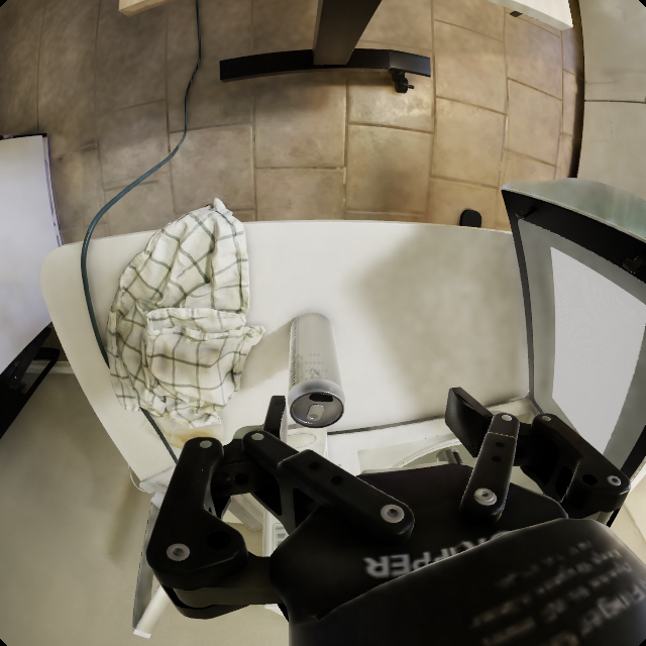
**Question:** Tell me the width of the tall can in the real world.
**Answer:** roughly 5.4 centimeters

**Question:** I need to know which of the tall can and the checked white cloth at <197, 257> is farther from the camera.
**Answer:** It's the checked white cloth.

